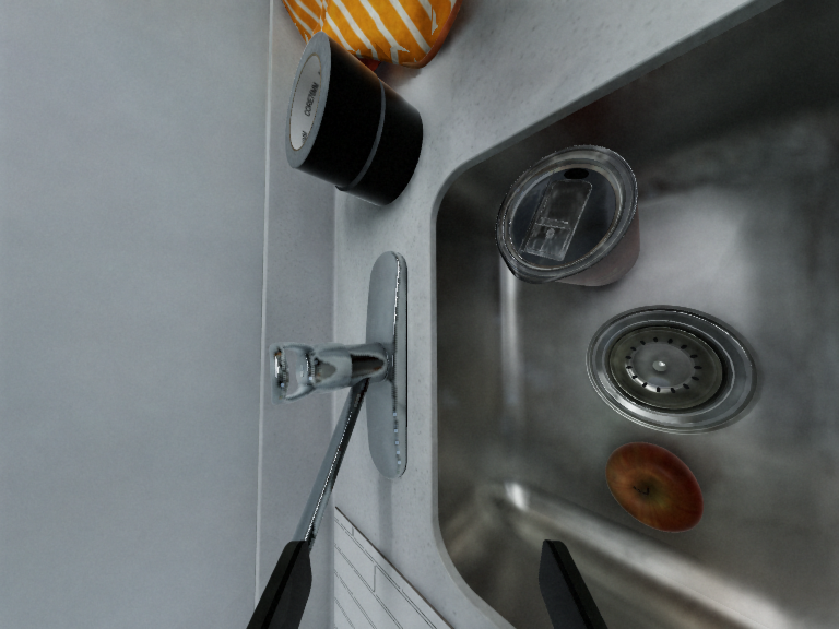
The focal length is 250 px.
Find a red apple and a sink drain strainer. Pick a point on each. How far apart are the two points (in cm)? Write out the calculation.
Red apple: at (657, 486), depth ≈ 20.4 cm
Sink drain strainer: at (668, 380), depth ≈ 25.7 cm
Gap in the image plane ≈ 9.5 cm
Depth gap = 25.7 − 20.4 = 5.3 cm
Total distance = √(gap in the image plane² + depth gap²) = √(9.5² + 5.3²) = 10.9 cm
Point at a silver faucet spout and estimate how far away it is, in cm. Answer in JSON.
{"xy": [367, 355], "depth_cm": 25.3}
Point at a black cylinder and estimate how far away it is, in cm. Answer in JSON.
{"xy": [377, 178], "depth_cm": 26.2}
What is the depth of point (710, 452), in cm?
21.7
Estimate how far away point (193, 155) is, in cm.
29.9
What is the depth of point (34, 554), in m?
0.22
